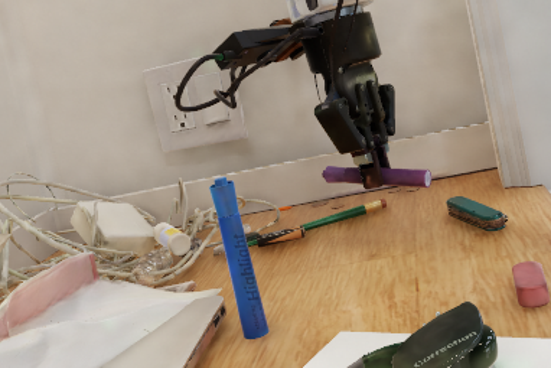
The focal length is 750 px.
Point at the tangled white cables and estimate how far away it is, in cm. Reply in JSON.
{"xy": [3, 272], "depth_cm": 65.1}
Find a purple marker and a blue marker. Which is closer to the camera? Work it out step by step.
Purple marker: at (410, 178), depth ≈ 74.7 cm
Blue marker: at (245, 292), depth ≈ 54.3 cm
Comparison: 54.3 < 74.7
Closer to the camera: blue marker
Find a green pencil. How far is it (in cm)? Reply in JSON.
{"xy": [325, 220], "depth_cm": 81.1}
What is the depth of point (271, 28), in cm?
77.4
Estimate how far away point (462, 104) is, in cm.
90.6
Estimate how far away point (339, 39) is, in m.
0.736
